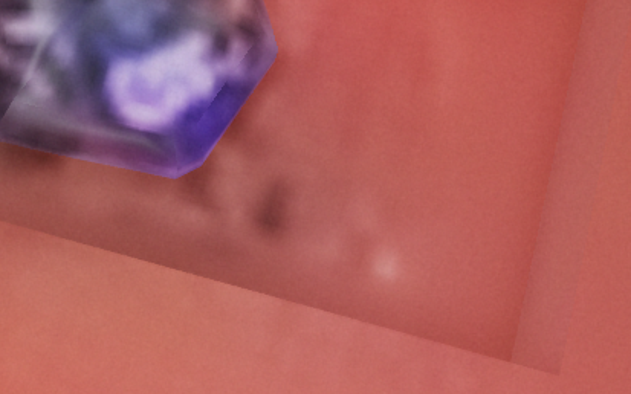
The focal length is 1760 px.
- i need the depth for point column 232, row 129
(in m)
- 0.171 m.
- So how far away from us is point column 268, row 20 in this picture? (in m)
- 0.171 m.
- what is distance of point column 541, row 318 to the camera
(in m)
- 0.159 m.
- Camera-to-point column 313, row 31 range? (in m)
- 0.177 m.
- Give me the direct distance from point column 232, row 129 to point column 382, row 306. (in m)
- 0.023 m.
